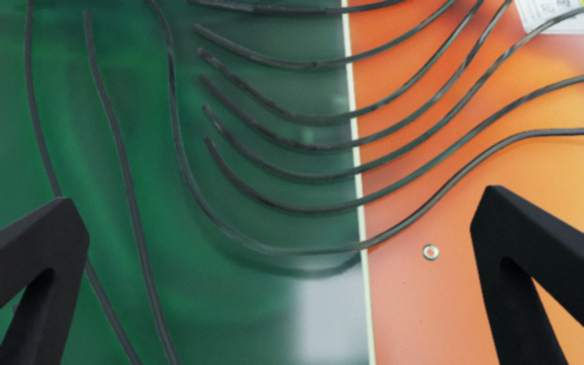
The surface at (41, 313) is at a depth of 3 inches.
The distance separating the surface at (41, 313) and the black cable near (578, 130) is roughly 9 inches.
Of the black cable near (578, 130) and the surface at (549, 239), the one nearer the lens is the surface at (549, 239).
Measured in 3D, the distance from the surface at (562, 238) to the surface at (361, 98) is 7 inches.
